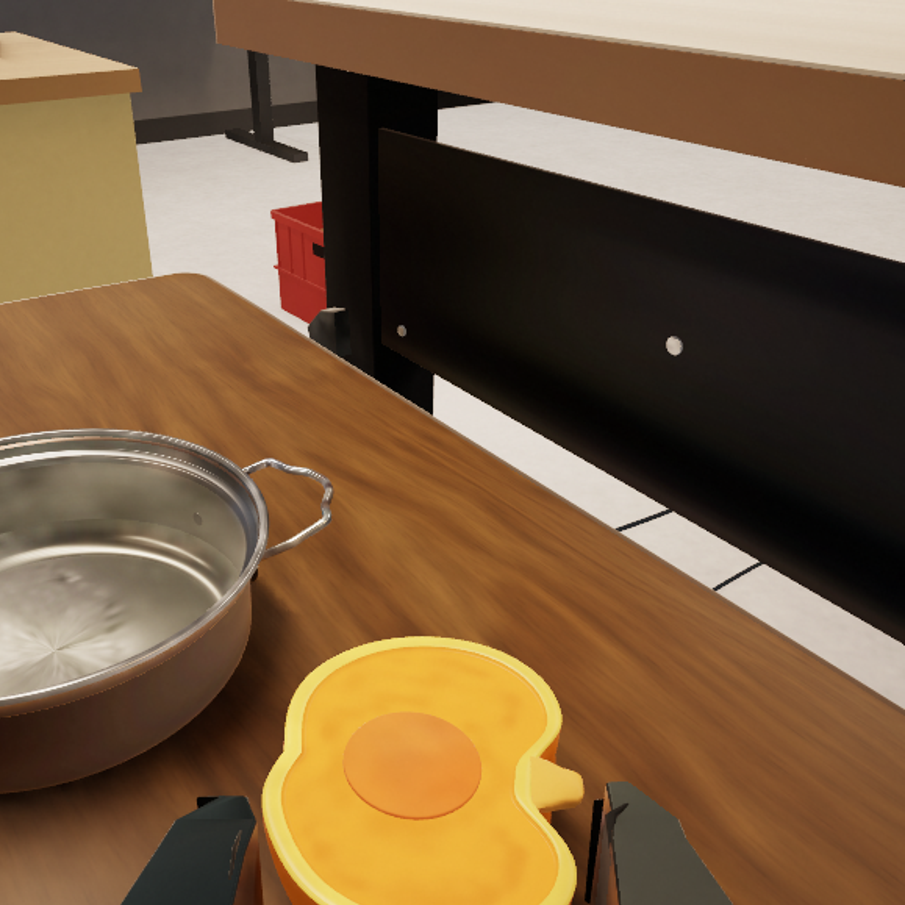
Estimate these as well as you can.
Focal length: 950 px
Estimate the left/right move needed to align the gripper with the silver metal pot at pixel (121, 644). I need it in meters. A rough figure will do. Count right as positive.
-0.07

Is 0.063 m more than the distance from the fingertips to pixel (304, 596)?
nope

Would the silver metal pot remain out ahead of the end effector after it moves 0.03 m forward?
yep

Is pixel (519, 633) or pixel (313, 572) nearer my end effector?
pixel (519, 633)

